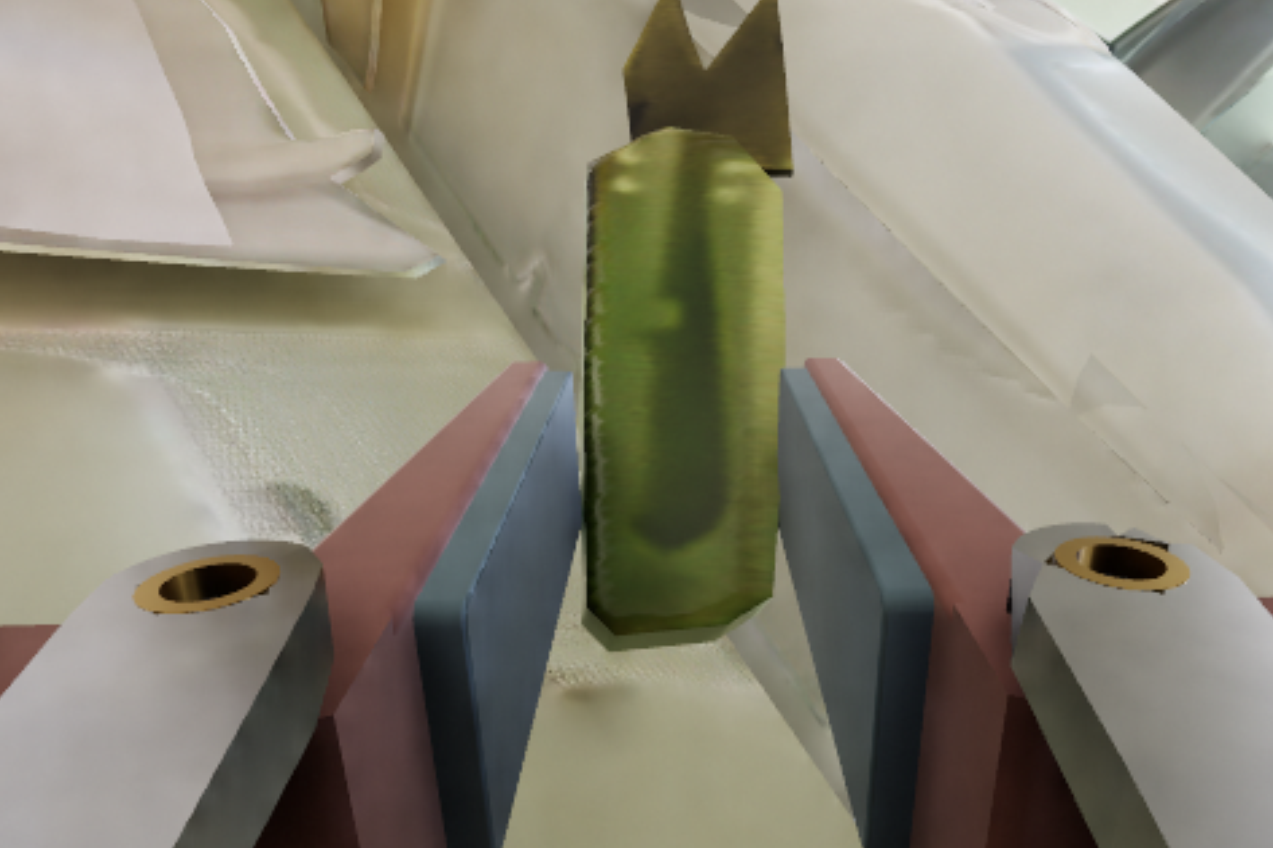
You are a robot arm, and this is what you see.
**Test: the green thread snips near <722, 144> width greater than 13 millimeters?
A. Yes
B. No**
A

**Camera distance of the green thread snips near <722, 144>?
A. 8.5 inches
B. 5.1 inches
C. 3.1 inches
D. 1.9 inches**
B

